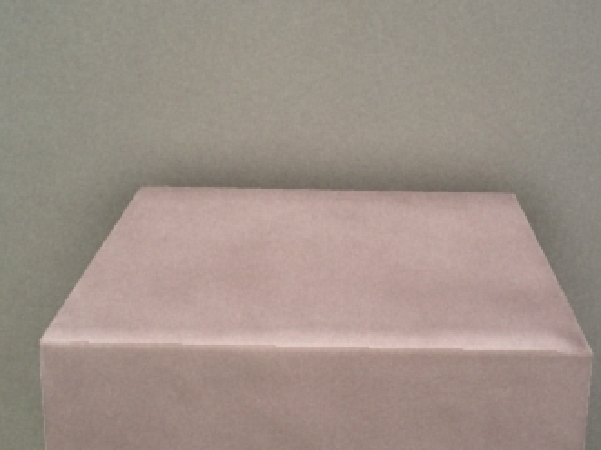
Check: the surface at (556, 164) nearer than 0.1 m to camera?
nope

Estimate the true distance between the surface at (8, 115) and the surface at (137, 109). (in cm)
approximately 2.0 cm

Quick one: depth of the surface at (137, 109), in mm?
approximately 173 mm

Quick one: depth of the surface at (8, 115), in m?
approximately 0.174 m

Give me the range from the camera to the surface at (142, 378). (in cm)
approximately 12.0 cm

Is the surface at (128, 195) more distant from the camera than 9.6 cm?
yep

